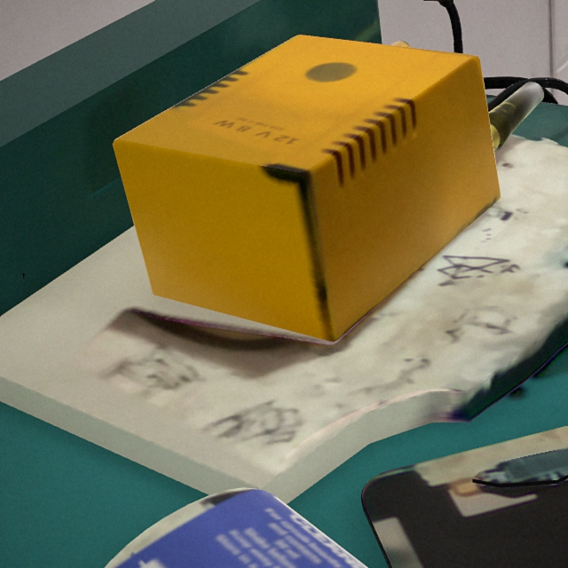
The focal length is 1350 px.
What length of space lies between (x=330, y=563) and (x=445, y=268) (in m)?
0.126

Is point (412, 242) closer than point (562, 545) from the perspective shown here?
No

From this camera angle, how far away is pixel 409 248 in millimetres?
346

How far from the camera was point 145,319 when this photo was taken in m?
0.351

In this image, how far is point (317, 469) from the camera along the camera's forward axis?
0.972 feet

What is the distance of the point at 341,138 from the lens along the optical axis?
12.50 inches

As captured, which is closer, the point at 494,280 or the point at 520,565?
the point at 520,565

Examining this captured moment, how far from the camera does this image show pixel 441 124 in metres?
0.344

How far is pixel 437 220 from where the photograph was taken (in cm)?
35.4

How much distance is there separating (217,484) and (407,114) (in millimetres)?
103

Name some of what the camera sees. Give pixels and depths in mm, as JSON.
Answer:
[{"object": "yellow soldering station", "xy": [335, 201], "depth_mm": 315}]

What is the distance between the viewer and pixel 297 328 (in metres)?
0.332

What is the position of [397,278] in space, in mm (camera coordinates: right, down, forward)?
(29, -1, 344)

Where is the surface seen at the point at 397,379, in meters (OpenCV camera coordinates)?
(0.026, 0.022, 0.312)

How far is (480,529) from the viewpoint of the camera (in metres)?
0.270

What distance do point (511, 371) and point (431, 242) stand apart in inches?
2.09

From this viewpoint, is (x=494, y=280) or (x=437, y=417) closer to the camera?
(x=437, y=417)

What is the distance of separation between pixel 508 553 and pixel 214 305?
11.4 centimetres
